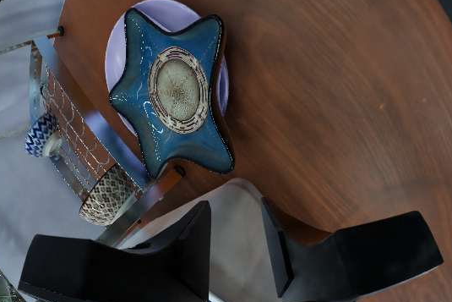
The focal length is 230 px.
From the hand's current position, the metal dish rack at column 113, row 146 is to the left.
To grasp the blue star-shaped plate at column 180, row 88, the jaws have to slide left.
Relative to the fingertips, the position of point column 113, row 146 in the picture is higher.
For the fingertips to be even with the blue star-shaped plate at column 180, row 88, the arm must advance 154 mm.
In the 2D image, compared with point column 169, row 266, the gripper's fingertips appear higher.
